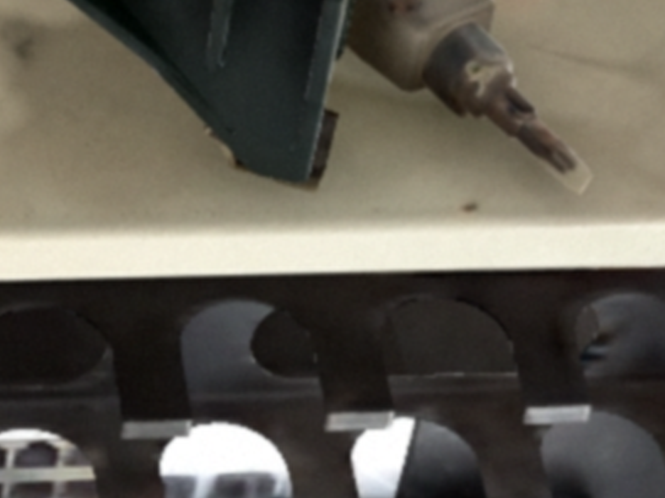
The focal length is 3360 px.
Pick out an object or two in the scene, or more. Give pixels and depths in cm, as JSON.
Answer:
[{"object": "beige rack cabinet", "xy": [595, 251], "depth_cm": 73.9}]

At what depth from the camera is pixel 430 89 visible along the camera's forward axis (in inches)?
29.46

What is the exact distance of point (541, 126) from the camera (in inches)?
28.95

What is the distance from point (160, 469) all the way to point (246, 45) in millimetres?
213

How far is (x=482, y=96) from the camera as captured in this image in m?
0.738

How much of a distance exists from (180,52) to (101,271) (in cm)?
5.7

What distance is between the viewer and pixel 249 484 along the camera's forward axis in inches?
35.87

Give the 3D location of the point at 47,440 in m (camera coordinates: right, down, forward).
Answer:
(-0.075, 0.050, 0.883)

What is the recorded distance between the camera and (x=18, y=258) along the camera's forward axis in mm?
709

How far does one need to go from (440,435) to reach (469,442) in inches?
0.99

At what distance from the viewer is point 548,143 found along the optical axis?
0.733 metres

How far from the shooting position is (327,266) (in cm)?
72.7

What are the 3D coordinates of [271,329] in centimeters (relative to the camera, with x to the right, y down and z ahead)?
(-1.7, 2.2, 91.6)

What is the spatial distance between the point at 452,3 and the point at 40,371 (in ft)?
0.658

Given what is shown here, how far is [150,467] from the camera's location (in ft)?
2.846
